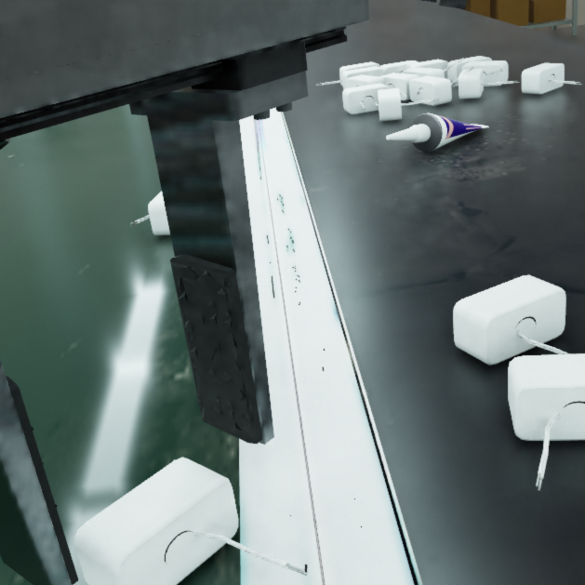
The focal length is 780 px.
### Estimate the camera's range to the white block at pixel (163, 512). Use m. Answer in a sentence.
It's roughly 0.194 meters from the lens.

### Which is further off, the point at (357, 195) or the point at (549, 414)? Tell me briefly.
The point at (357, 195), I'd say.

### Can you see whether the point at (39, 350) or the point at (318, 526) is farther from the camera? Tell me briefly.
the point at (39, 350)

### Estimate the distance between the camera and the point at (286, 174). Use m. Tell me briefly.
Roughly 0.526 meters.

### What's the length of the vector from the point at (155, 507) to the white block at pixel (163, 512)? Use m. Answer in a sentence.
They're about 0.003 meters apart.

### I'd like to know the distance between the point at (286, 174) and the point at (549, 414). Use m. Tell me briefly.
Roughly 0.328 meters.

